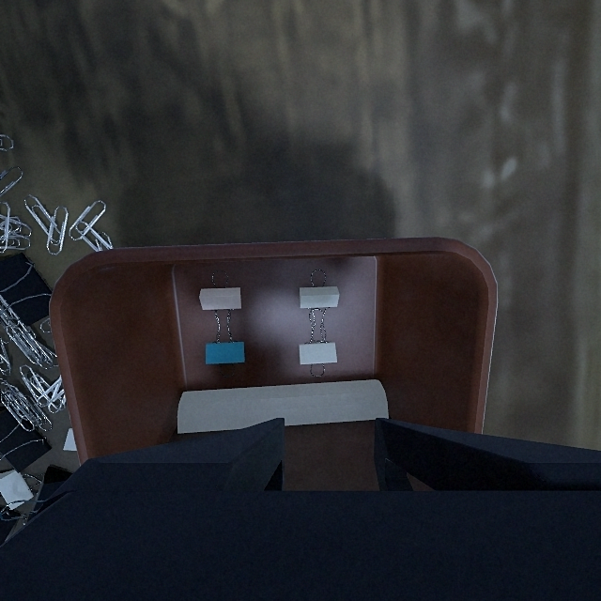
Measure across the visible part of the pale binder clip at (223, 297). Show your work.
True span ≈ 1.8 cm
Endpoints: (211, 288), (239, 308)
Apparent span = √((239 − 211)² + (308 − 288)²) = 34 px
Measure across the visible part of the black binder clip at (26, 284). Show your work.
True span ≈ 3.4 cm
Endpoints: (26, 257), (26, 326)
Apparent span = 326 − 257 = 69 px
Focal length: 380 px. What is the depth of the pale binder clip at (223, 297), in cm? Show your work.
Depth = focal length × true span / apparent span = 380 × 1.8 / 34 = 20.1 cm
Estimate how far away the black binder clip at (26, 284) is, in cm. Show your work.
Depth = focal length × true span / apparent span = 380 × 3.4 / 69 = 18.7 cm
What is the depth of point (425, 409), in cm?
16.5
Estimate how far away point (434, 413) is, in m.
0.16
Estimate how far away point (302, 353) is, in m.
0.21
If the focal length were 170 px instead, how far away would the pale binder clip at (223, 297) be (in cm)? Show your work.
Depth = focal length × true span / apparent span = 170 × 1.8 / 34 = 9.0 cm
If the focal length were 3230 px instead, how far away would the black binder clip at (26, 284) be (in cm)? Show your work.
Depth = focal length × true span / apparent span = 3230 × 3.4 / 69 = 159.2 cm
